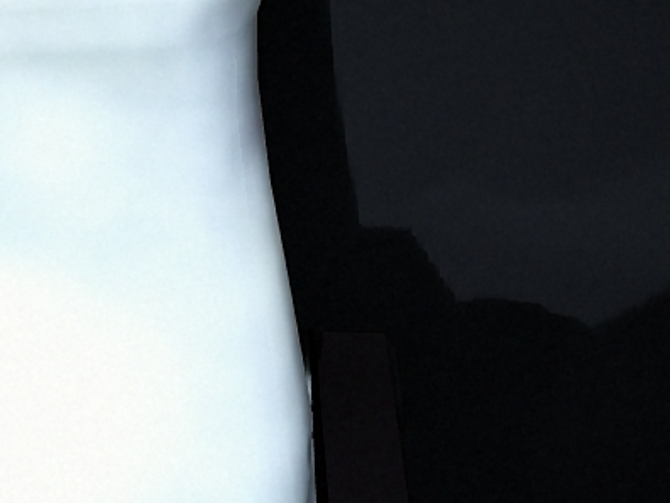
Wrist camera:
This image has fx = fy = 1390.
Query: Estimate the distance that separates pixel <14, 19> and pixel <239, 486>. (Unit: inches) Return JSON.
Result: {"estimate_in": 1.4}
Query: What's the z-distance of pixel <230, 12> from the camera? (Unit: inches) Return JSON.
Result: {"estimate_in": 3.0}
Query: Tell me the distance between the camera and pixel <236, 287>. (Unit: inches) Return JSON.
Result: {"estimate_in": 3.5}
Query: For this image, determine the depth of pixel <239, 486>. (Unit: inches) Return JSON.
Result: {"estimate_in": 3.7}
Query: Quick one: depth of pixel <80, 322>? (Unit: inches) Return JSON.
Result: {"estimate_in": 3.4}
Query: Give me the depth of pixel <14, 19>. (Unit: inches) Return JSON.
Result: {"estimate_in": 2.9}
